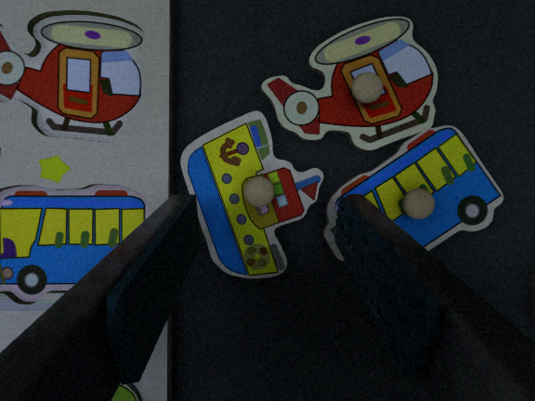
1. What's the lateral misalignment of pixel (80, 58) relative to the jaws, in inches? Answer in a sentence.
Seen from the wrist camera, pixel (80, 58) is offset from the fingertips by 3.5 in left.
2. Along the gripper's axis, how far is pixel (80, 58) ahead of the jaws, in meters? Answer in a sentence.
The gripper's remaining advance to be level with pixel (80, 58) is 0.052 m.
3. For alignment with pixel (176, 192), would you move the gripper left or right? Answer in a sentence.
Relative to the gripper, pixel (176, 192) is on the left.
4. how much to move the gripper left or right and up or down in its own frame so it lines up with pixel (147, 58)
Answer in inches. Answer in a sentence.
The in-plane displacement from the gripper axis to pixel (147, 58) amounts to 2.2 in left and 2.3 in up.
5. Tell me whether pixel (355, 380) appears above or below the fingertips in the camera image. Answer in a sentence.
In the camera image, pixel (355, 380) is below the fingertips.
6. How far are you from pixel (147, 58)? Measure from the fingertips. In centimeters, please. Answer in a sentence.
The distance separating pixel (147, 58) from the fingertips is 9.6 cm.
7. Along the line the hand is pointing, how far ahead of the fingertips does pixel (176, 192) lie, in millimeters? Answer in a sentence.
Projected onto the approach axis, the distance from the fingertips to pixel (176, 192) comes to 34 mm.
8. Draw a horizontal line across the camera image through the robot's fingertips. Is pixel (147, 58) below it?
No.
